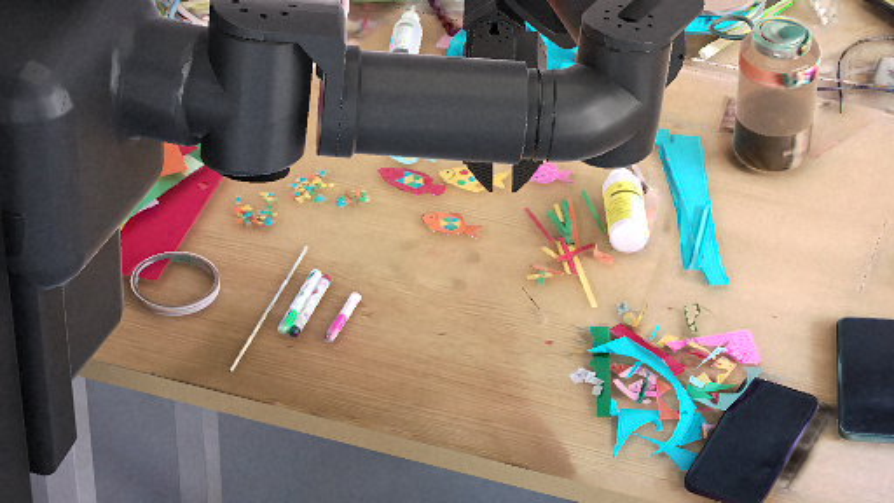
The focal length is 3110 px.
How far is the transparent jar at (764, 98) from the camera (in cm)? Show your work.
Physical size ~ 16.0 cm
Opposite edges: (764, 17), (764, 170)
Apparent size = 170 - 17 = 153 px
Distance from the camera = focal length * physical size / apparent size = 3110 * 16.0 / 153 = 325.2 cm
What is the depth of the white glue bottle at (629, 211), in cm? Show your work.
Physical size ~ 3.8 cm
Opposite edges: (606, 215), (644, 209)
Apparent size = sqrt((644 - 606)**2 + (215 - 209)**2) = 38 px
Distance from the camera = focal length * physical size / apparent size = 3110 * 3.8 / 38 = 311.0 cm
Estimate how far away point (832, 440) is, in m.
2.871
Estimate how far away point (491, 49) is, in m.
2.849
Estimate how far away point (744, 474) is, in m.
2.821
